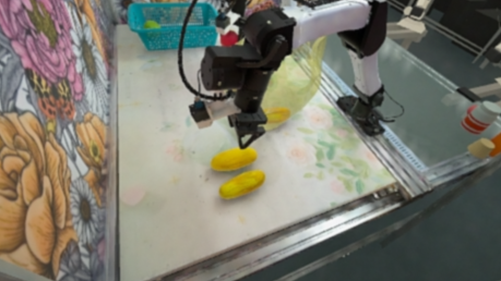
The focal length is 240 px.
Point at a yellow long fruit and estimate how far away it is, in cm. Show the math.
Position in the image: (238, 184)
Edges: (219, 193), (265, 175)
Size in pixels = √((265 - 219)² + (193 - 175)²) = 49 px
Real size ≈ 11.7 cm
Distance from the camera = focal length · real size / size in pixels = 240 · 11.7 / 49 = 57.3 cm
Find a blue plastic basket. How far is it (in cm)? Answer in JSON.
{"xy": [135, 10], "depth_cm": 101.5}
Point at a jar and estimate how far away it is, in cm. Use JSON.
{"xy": [477, 118], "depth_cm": 83.8}
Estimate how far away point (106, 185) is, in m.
0.574
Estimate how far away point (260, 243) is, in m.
0.566
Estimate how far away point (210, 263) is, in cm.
52.4
